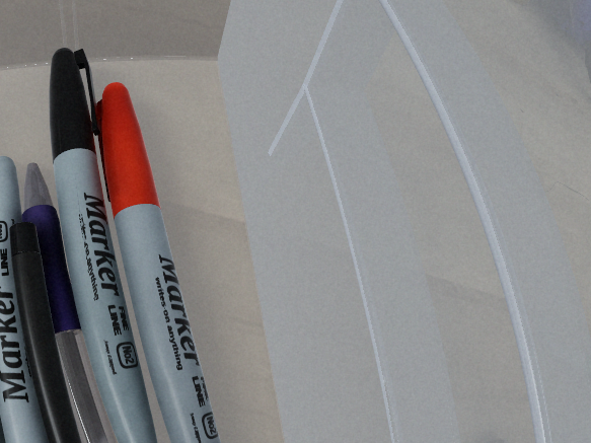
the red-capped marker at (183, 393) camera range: 9 cm
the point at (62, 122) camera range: 11 cm
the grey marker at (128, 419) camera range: 9 cm
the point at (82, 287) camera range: 9 cm
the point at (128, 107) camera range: 12 cm
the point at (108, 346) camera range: 9 cm
